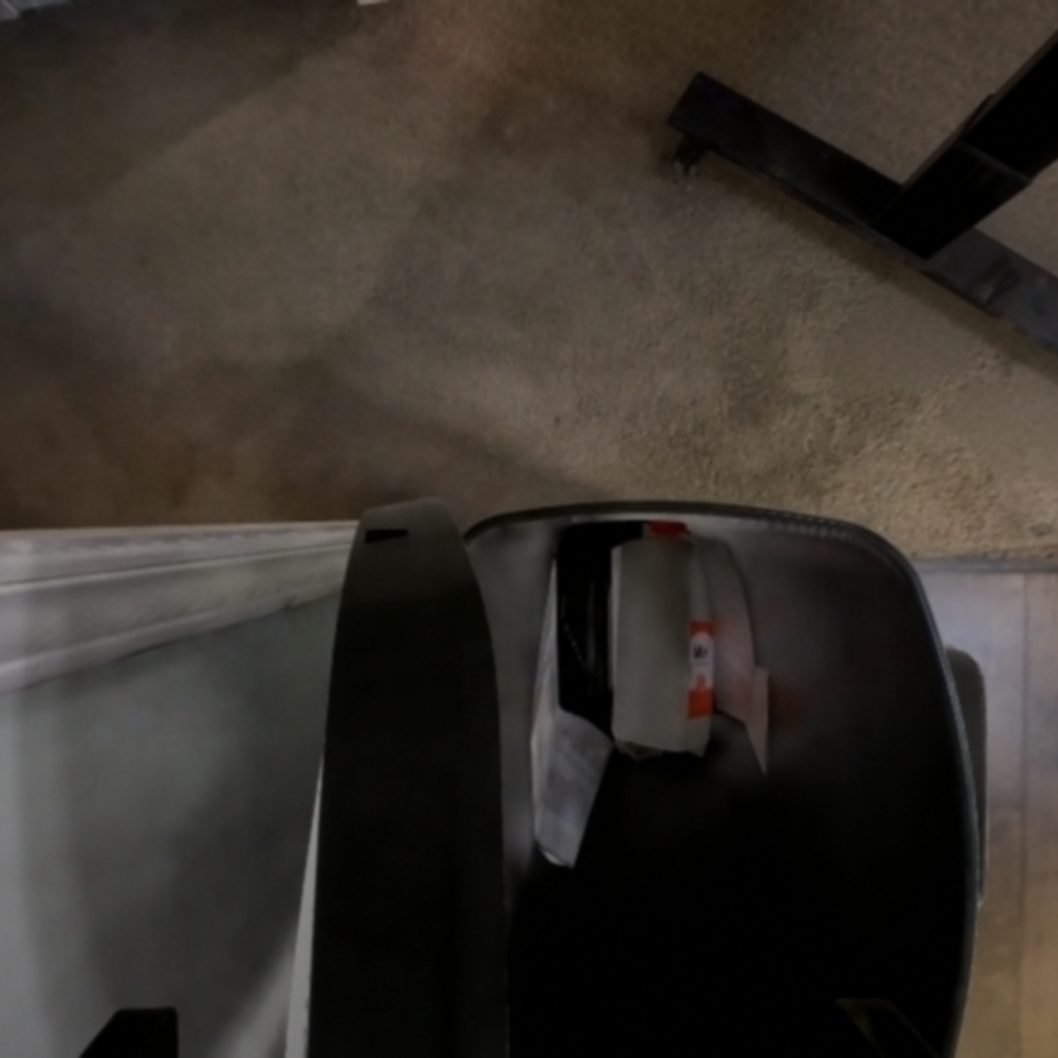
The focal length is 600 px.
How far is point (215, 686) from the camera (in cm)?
41.2
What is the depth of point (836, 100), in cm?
82.9
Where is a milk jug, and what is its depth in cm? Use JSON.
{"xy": [680, 634], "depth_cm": 62.6}
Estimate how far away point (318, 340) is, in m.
0.969
